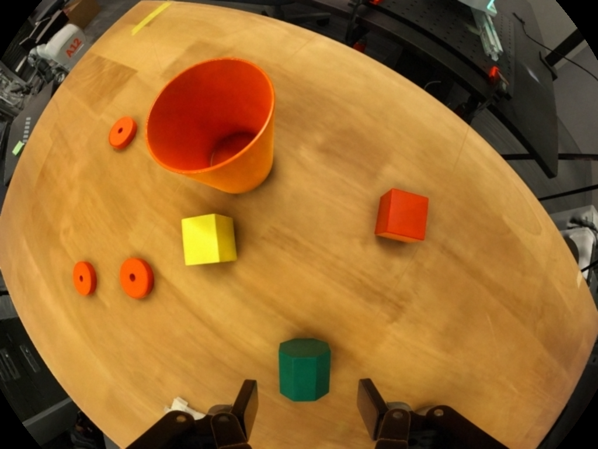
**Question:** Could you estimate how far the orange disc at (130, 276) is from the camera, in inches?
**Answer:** 6.7 in

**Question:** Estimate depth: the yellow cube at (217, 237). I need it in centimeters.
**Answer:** 15.6 cm

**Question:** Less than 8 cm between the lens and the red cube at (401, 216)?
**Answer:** No

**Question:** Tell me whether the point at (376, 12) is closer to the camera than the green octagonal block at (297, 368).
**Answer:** No

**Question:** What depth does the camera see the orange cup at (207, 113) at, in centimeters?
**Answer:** 15.3 cm

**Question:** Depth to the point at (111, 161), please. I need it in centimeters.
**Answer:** 19.2 cm

